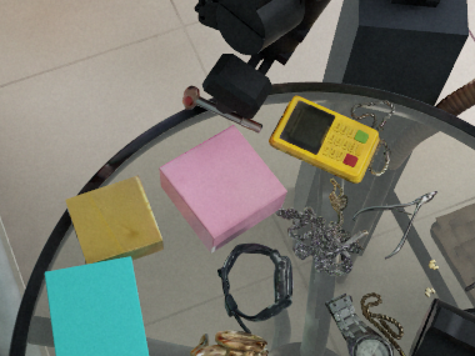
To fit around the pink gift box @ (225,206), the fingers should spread four inches.
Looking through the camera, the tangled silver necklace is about forty-one inches away.
